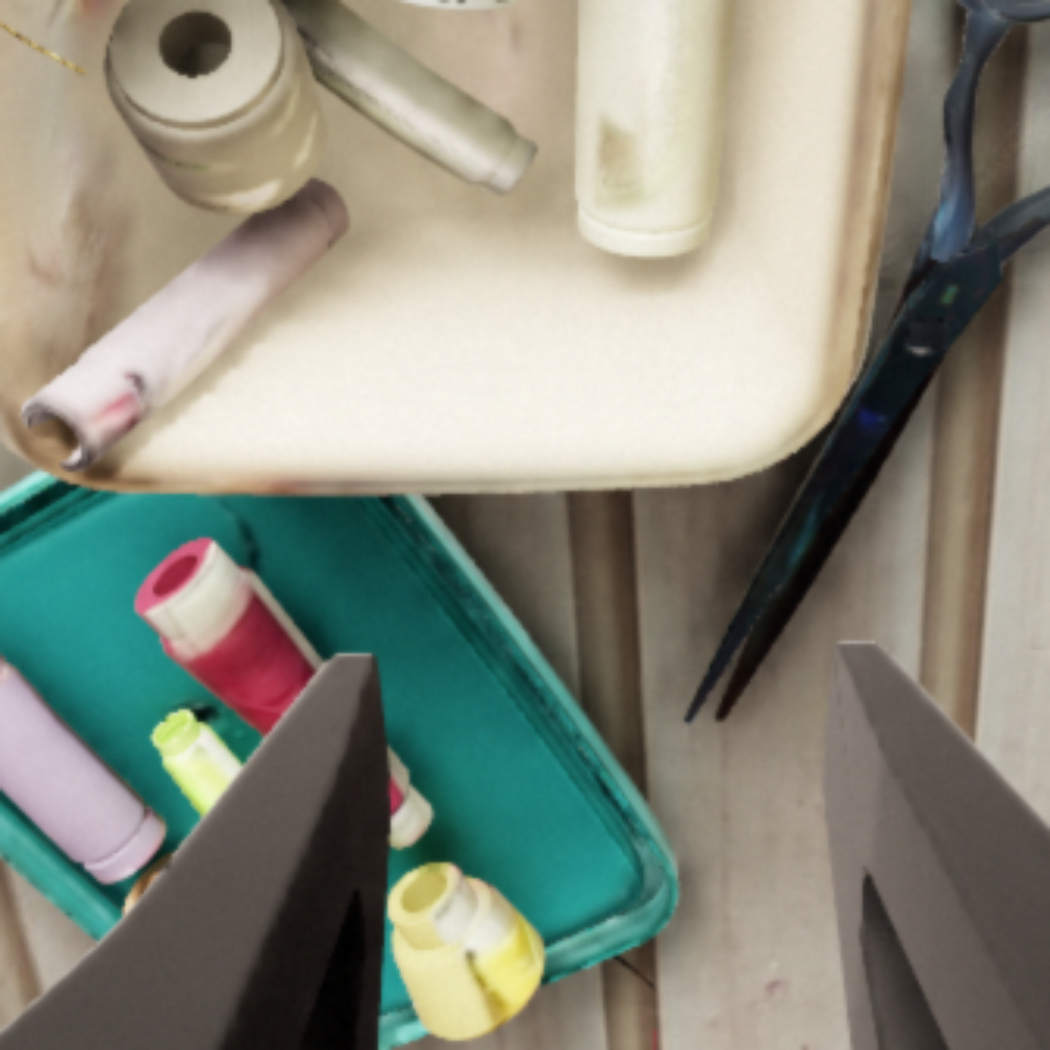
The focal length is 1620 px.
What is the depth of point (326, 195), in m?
0.220
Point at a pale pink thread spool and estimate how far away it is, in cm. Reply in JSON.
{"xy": [179, 323], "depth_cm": 19.3}
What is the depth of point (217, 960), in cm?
7.2
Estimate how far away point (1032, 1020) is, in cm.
6.7
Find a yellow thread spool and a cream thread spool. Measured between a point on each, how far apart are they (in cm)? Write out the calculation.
Yellow thread spool: at (439, 914), depth ≈ 25.6 cm
Cream thread spool: at (673, 51), depth ≈ 19.8 cm
Offset in the image plane ≈ 13.2 cm
Depth offset = 25.6 - 19.8 = 5.8 cm
Total distance = sqrt(offset in the image plane^2 + depth offset^2) = sqrt(13.2^2 + 5.8^2) = 14.4 cm
